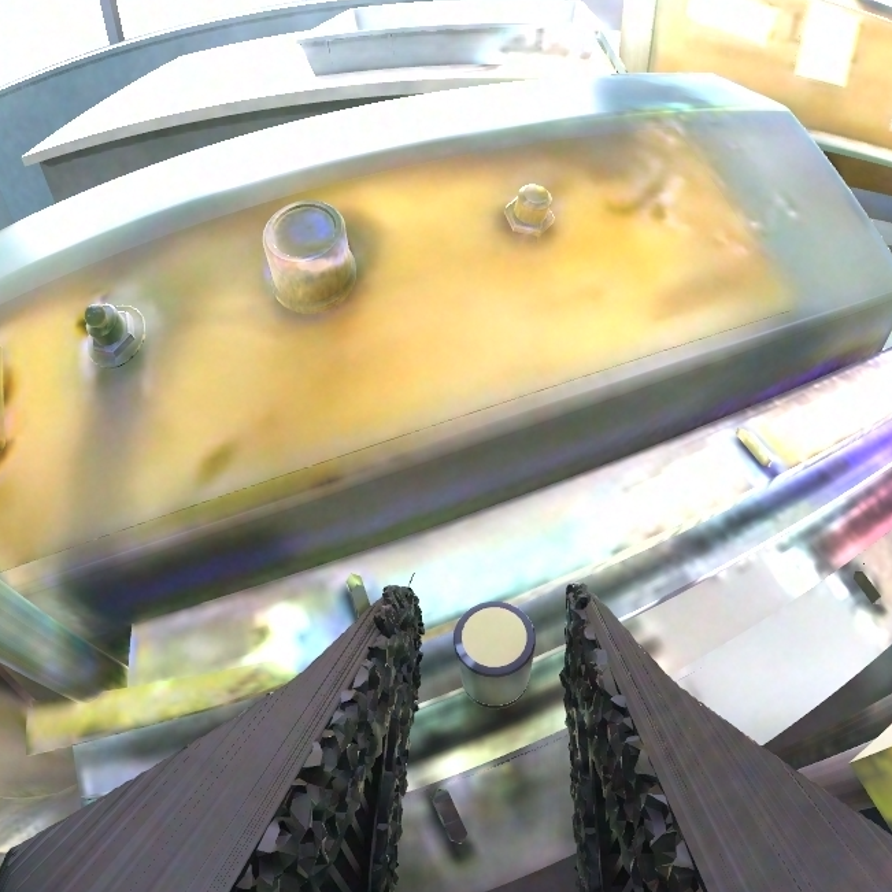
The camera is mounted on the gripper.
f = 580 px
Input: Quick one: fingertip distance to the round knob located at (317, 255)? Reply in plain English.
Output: The gap from the gripper tips to the round knob located at (317, 255) is around 0.081 meters.
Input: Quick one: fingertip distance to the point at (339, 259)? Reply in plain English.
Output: The gap from the gripper tips to the point at (339, 259) is around 0.082 meters.
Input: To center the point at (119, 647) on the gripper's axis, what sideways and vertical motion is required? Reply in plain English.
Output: In the gripper frame, pointing the fingers straight at the point at (119, 647) calls for a shift of 0.106 meters left and 0.041 meters down.
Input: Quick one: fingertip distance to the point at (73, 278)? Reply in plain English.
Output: The gap from the gripper tips to the point at (73, 278) is around 0.140 meters.
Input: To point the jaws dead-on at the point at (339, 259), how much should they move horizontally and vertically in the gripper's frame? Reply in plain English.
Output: The in-plane displacement from the gripper axis to the point at (339, 259) amounts to 0.035 meters left and 0.052 meters up.
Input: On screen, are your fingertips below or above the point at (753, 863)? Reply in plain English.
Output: The fingertips appear above the point at (753, 863) in the image.
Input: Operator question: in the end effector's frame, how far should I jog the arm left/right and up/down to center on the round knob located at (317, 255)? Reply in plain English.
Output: To center the round knob located at (317, 255) on the tool axis, the gripper moves 0.038 meters left and 0.054 meters up.
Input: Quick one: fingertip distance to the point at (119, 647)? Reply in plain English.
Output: The gap from the gripper tips to the point at (119, 647) is around 0.115 meters.
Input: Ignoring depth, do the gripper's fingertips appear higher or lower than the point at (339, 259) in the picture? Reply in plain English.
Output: In the picture, the gripper's fingertips appear lower than the point at (339, 259).
